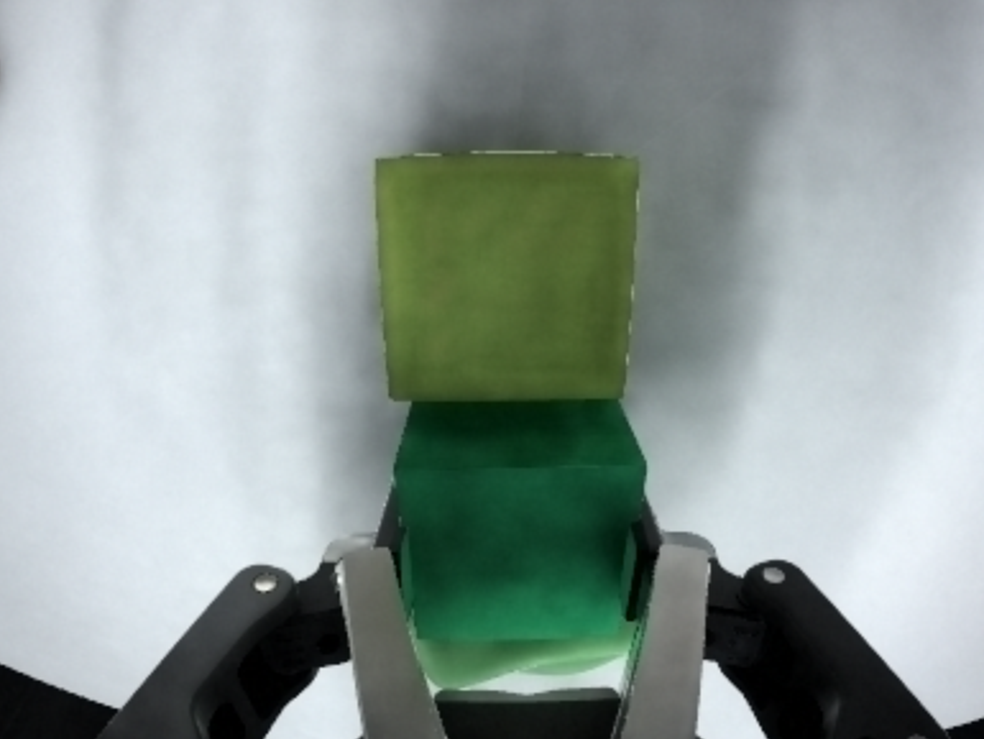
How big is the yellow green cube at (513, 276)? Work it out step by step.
Real size: about 5.4 cm
Endpoints: (378, 276), (633, 276)
Size in the image = 633 - 378 = 255 px
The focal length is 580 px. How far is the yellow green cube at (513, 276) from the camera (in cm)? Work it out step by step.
Depth = focal length * real size / size in the image = 580 * 5.4 / 255 = 12.3 cm
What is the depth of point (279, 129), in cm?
15.2
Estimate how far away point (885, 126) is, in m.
0.146
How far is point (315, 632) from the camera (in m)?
0.105
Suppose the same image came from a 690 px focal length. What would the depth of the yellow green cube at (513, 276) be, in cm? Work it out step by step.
Depth = focal length * real size / size in the image = 690 * 5.4 / 255 = 14.6 cm
